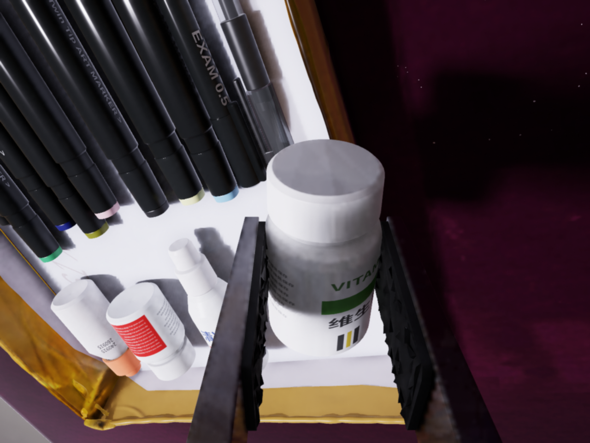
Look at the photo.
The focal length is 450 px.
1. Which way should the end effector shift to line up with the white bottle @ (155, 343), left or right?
left
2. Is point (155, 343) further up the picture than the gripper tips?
no
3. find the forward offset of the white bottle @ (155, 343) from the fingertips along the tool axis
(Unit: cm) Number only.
6.9
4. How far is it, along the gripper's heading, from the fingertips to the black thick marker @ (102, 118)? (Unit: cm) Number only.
8.1
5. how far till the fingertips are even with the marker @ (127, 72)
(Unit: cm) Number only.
7.7
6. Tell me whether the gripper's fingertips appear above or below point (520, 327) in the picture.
above
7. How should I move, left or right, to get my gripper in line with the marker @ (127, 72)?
left
